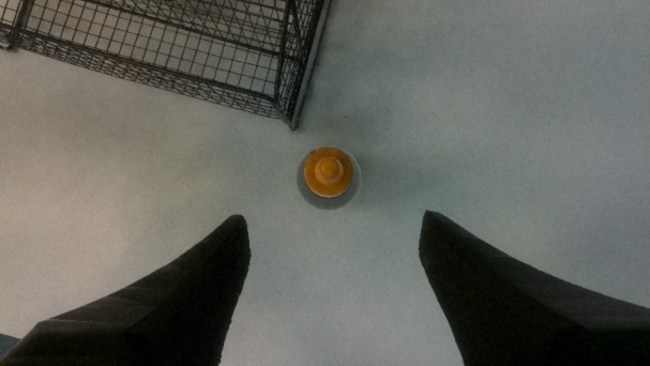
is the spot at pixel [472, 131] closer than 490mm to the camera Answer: yes
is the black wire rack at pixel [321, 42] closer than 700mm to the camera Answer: yes
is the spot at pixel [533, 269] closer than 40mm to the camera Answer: no
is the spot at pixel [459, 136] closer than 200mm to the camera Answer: no
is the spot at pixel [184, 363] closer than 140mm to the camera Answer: yes
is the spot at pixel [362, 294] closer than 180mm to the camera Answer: no
